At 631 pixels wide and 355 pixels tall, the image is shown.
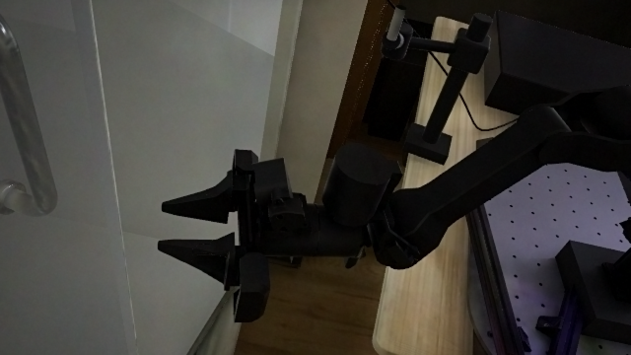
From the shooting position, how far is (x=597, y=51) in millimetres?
1246

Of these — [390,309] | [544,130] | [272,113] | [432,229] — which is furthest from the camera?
[272,113]

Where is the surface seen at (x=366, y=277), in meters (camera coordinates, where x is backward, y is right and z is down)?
(-1.645, 0.170, 0.336)

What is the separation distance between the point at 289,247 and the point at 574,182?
28.03 inches

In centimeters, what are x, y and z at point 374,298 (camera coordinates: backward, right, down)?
(-159.2, 19.0, 39.2)

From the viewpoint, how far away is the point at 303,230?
48.5cm

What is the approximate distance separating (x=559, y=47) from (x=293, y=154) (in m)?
0.719

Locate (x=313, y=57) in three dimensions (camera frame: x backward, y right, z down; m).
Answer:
(-1.105, -0.006, -0.270)

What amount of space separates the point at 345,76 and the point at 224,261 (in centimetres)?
73.6

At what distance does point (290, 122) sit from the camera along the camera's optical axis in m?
1.235

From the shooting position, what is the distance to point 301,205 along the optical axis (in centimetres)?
44.6

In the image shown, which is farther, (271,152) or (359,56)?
(359,56)

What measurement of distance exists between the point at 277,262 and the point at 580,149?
1.259 metres

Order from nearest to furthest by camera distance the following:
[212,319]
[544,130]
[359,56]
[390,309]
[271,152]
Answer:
1. [544,130]
2. [390,309]
3. [271,152]
4. [212,319]
5. [359,56]

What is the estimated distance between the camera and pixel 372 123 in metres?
2.156

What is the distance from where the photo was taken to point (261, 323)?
145.3cm

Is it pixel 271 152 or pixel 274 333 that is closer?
pixel 271 152

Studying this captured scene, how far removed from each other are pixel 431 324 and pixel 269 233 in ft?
1.074

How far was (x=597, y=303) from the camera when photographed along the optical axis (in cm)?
69.0

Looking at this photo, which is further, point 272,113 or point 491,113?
point 272,113

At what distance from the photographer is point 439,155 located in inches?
36.50

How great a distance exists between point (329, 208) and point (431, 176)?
0.473 m

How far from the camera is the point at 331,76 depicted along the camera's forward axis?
1.131 metres
